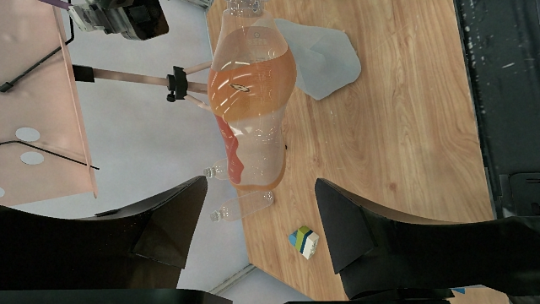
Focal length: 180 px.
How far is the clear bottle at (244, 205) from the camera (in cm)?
55.1
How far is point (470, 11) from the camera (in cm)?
24.6
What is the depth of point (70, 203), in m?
0.480
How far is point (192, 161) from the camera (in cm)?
70.4
